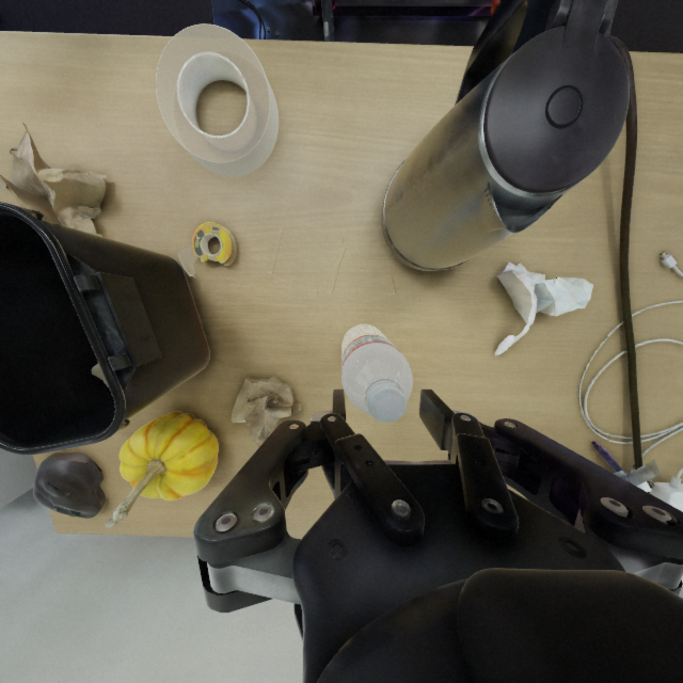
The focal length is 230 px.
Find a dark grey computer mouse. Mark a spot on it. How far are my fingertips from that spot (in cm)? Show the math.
Where the fingertips would meet: at (382, 401), depth: about 16.6 cm
Dark grey computer mouse: at (65, 490), depth: about 36.3 cm
Ahead = object depth - fingertip depth = 36.3 - 16.6 = 19.7 cm
Right of the fingertips: about -46.1 cm
Down from the fingertips: about 19.2 cm
Straight-line distance = sqrt(ahead^2 + right^2 + down^2) = sqrt(19.7^2 + (-46.1)^2 + 19.2^2) = 53.7 cm
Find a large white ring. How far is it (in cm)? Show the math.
Position in the image: (187, 59)
Edge pixels: (167, 125), (266, 76)
Apparent size = sqrt((266 - 167)^2 + (125 - 76)^2) = 110 px
True size: about 12.5 cm
Depth = focal length * true size / apparent size = 230 * 12.5 / 110 = 26.1 cm
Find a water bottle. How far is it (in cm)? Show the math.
Position in the image: (376, 354)
Edge pixels: (341, 378), (403, 355)
Apparent size = sqrt((403 - 341)^2 + (378 - 355)^2) = 66 px
True size: about 5.6 cm
Depth = focal length * true size / apparent size = 230 * 5.6 / 66 = 19.5 cm
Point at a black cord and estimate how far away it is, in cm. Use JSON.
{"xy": [629, 153], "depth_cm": 27.4}
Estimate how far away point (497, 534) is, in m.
0.059
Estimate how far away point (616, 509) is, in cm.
6.7
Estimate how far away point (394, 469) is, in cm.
8.7
